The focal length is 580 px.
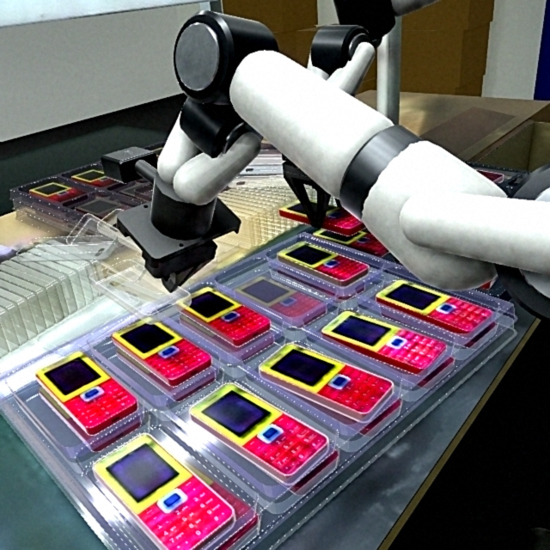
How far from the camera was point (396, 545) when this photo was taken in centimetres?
125.6

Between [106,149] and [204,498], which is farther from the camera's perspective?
[106,149]

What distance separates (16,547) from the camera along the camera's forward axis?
0.440m

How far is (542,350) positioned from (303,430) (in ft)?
3.387

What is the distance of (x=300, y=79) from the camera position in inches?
15.11

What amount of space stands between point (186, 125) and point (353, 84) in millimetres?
245

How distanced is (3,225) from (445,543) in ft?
3.656

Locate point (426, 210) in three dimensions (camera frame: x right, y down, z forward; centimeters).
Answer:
(8.1, -3.5, 30.9)

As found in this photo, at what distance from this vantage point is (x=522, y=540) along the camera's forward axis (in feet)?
3.410

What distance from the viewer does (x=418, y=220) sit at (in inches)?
12.24

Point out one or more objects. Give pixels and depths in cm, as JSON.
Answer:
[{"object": "clear case", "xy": [132, 294], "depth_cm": 61.3}, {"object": "red phone", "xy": [171, 522], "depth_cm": 40.9}]

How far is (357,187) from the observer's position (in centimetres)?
35.1

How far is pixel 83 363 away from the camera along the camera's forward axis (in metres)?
0.592

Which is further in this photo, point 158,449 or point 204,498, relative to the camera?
point 158,449

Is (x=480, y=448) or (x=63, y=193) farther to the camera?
(x=480, y=448)

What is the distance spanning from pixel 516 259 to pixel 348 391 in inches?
10.55

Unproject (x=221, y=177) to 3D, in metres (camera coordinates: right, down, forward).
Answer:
(-0.044, -0.081, 0.477)

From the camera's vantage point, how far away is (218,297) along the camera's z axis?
691 millimetres
